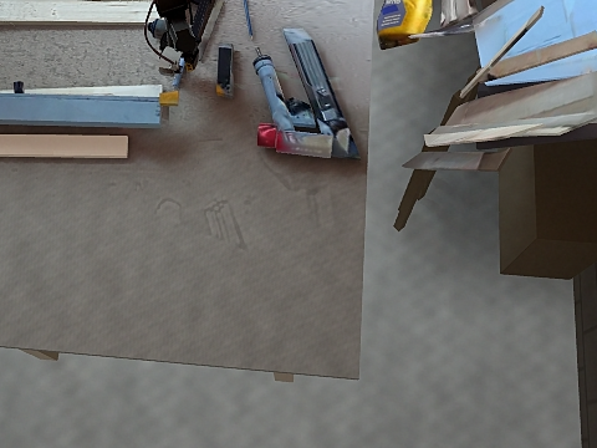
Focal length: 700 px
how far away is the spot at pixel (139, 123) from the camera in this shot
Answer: 1.90 metres
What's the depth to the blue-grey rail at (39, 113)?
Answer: 1.91 metres
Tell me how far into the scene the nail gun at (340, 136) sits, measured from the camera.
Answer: 1.94 metres
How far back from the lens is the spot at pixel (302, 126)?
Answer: 1.96 metres
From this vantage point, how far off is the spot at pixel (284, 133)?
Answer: 1.91 metres
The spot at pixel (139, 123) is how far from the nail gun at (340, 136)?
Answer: 0.55 metres
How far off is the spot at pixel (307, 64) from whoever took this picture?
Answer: 2.02 metres
